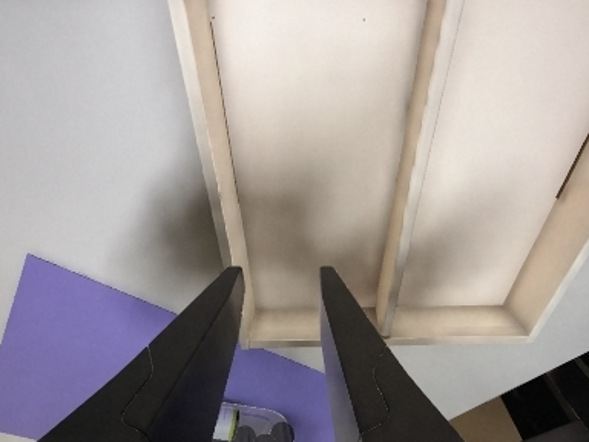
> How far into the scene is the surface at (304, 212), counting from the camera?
17 cm
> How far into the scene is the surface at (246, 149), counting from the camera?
15 cm
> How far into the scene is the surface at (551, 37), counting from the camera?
12 cm
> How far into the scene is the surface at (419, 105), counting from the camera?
12 cm
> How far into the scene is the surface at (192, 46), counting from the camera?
10 cm
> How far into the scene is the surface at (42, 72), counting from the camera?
14 cm
